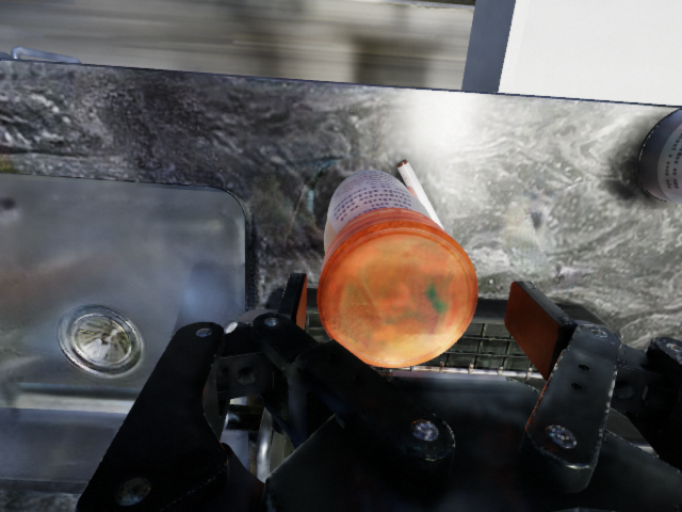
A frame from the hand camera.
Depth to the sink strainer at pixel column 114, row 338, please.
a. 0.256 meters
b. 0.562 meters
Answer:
b. 0.562 meters
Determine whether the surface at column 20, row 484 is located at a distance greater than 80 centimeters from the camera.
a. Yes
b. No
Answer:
b. No
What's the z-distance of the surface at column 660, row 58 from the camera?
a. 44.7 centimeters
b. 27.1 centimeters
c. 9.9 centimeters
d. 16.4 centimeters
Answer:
a. 44.7 centimeters
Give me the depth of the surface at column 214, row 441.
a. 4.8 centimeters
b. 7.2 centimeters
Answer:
b. 7.2 centimeters
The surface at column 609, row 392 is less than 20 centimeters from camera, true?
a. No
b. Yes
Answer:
b. Yes
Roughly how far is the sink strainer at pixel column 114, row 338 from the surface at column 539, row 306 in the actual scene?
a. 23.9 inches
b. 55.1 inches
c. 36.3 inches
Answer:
a. 23.9 inches
